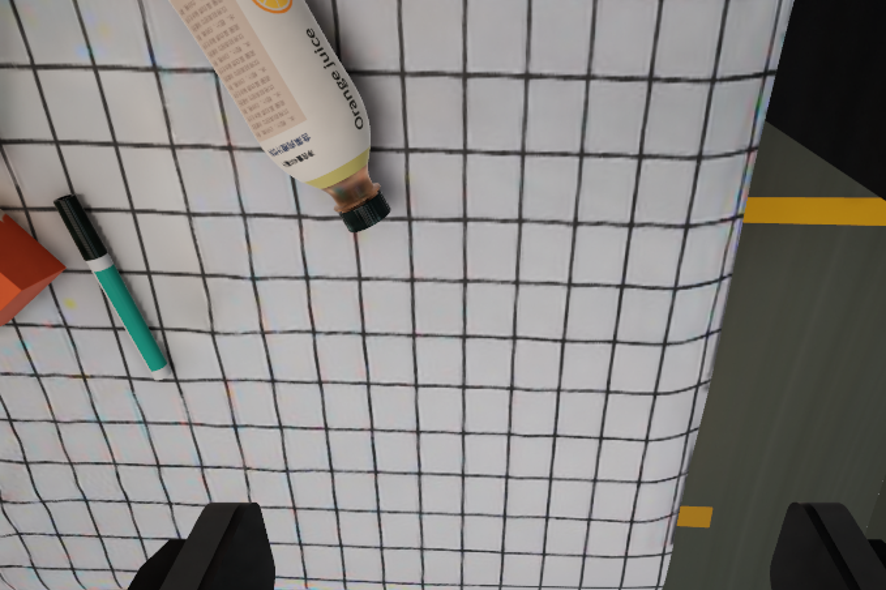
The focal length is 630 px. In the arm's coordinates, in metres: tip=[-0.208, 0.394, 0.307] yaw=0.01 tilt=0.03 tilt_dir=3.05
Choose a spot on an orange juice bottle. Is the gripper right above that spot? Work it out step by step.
Orange juice bottle: pixel (279, 38)
Going straight down, the gripper lands at: (522, 113)
Gap right in the picture ≈ -0.125 m
Gap up in the picture ≈ 0.049 m
Picture right, in the arm's axes = (cos(yaw), sin(yaw)) = (cos(0.01), sin(0.01)) = (1.000, 0.010)
Picture up, in the arm's axes = (-sin(yaw), cos(yaw)) = (-0.010, 1.000)
Move = gap right · picture right + gap up · picture up = -0.125 · (1.000, 0.010) + 0.049 · (-0.010, 1.000) = (-0.125, 0.048) m
New position = tip + move = (-0.208, 0.394) + (-0.125, 0.048) = (-0.333, 0.442) m
Length of the move = √((-0.125)² + 0.048²) = 0.134 m
Lined up (within 0.02 m)? 0.134 ≥ 0.02, so no
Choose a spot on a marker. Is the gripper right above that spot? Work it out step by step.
Marker: pixel (123, 307)
Going straight down, the gripper lands at: (522, 113)
Gap right in the picture ≈ -0.285 m
Gap up in the picture ≈ -0.136 m
Picture right, in the arm's axes = (cos(yaw), sin(yaw)) = (cos(0.01), sin(0.01)) = (1.000, 0.010)
Picture up, in the arm's axes = (-sin(yaw), cos(yaw)) = (-0.010, 1.000)
Move = gap right · picture right + gap up · picture up = -0.285 · (1.000, 0.010) + (-0.136) · (-0.010, 1.000) = (-0.284, -0.139) m
New position = tip + move = (-0.208, 0.394) + (-0.284, -0.139) = (-0.492, 0.255) m
Length of the move = √((-0.284)² + (-0.139)²) = 0.316 m
Lined up (within 0.02 m)? 0.316 ≥ 0.02, so no
